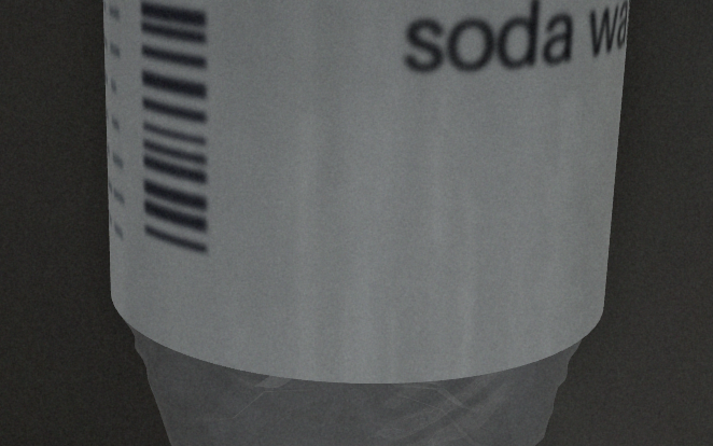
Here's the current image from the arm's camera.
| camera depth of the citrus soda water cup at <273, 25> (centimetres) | 13 |
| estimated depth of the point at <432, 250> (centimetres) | 13 |
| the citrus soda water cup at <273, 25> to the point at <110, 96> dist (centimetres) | 3 |
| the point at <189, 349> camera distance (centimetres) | 14 |
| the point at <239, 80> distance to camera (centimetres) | 13 |
